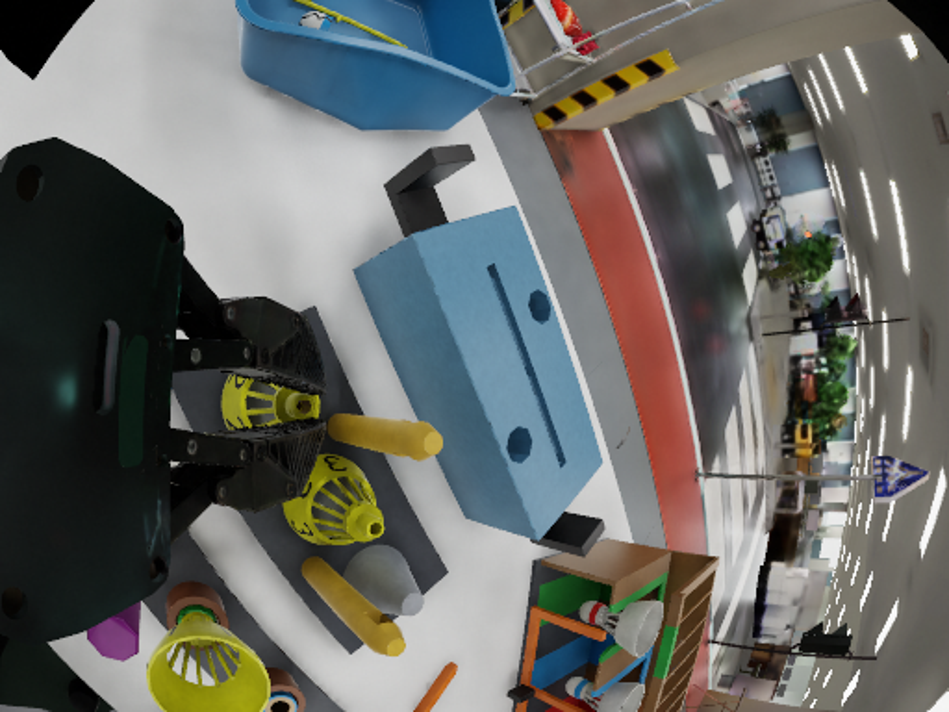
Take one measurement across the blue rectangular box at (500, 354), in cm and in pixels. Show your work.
Physical size ≈ 13.5 cm
Endpoints: (406, 393), (561, 330)
Size in pixels = √((561 − 406)² + (393 − 330)²) = 167 px
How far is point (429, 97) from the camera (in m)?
0.309
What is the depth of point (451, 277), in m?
0.259
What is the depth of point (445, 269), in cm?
25.7
